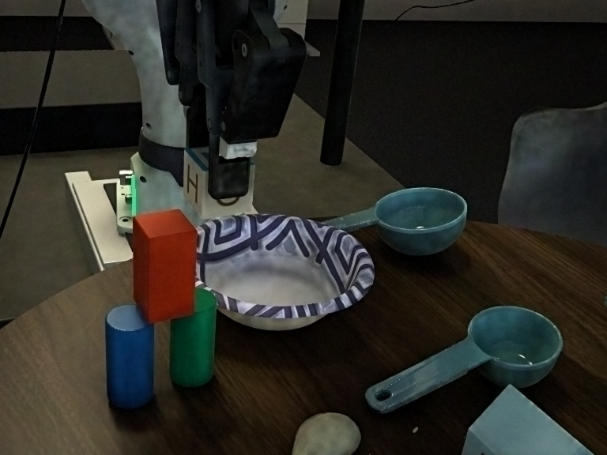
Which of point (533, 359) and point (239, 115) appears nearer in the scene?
point (239, 115)

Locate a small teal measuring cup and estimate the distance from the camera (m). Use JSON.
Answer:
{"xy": [518, 340], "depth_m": 0.555}

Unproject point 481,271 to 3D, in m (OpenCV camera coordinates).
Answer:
(0.157, 0.039, 0.668)

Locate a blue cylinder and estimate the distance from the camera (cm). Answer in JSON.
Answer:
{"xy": [122, 364], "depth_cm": 45.6}

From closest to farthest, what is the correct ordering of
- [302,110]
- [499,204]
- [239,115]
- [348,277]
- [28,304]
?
[239,115] < [348,277] < [28,304] < [302,110] < [499,204]

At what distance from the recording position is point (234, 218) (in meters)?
0.63

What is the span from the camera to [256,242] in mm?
634

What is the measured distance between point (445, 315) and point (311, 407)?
0.16 metres

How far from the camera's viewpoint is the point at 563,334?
1.951 feet

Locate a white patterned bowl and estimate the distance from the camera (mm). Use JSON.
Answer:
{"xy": [263, 255], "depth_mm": 634}

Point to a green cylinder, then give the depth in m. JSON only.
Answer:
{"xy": [193, 341], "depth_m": 0.478}

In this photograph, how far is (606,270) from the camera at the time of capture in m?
0.69

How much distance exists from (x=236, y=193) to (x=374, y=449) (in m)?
0.18

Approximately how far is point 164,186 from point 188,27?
639 millimetres

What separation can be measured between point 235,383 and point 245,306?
2.04 inches

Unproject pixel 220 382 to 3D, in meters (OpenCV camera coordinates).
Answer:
(-0.056, 0.103, 0.504)

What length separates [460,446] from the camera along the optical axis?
0.47 m

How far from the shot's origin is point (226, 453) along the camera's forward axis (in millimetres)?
450

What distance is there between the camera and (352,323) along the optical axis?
0.58 metres

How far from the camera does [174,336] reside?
481 mm

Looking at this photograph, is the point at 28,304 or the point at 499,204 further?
the point at 499,204
